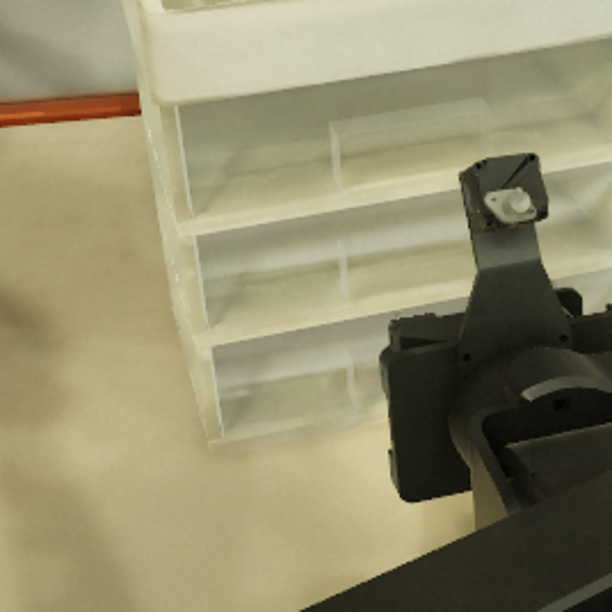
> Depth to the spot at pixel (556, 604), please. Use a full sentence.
Looking through the camera, the spot at pixel (556, 604) is about 12.0 inches away.
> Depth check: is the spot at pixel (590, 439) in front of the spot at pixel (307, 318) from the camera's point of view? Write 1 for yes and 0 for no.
1
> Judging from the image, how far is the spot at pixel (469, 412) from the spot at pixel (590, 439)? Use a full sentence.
The spot at pixel (590, 439) lies at a distance from the spot at pixel (469, 412) of about 2.6 inches.
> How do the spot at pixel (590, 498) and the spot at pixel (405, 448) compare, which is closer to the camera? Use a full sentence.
Looking at the spot at pixel (590, 498) and the spot at pixel (405, 448), the camera sits closer to the spot at pixel (590, 498).
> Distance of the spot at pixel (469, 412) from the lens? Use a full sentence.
From where the picture was taken, the spot at pixel (469, 412) is about 18.2 inches away.
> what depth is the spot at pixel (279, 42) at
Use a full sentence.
Seen from the camera, the spot at pixel (279, 42) lies at a depth of 20.4 inches.
